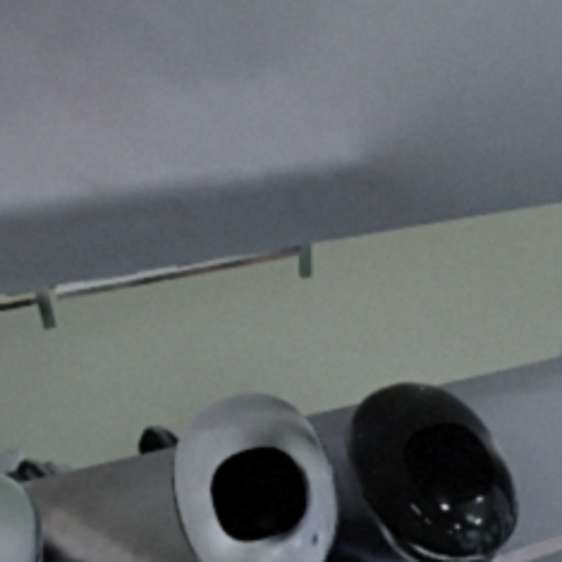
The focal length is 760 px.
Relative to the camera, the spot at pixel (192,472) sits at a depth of 1.49 meters.
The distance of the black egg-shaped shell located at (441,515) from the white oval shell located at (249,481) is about 0.37 meters.
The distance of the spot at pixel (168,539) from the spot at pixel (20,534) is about 0.32 meters.
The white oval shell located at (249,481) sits 1.43 meters from the camera.
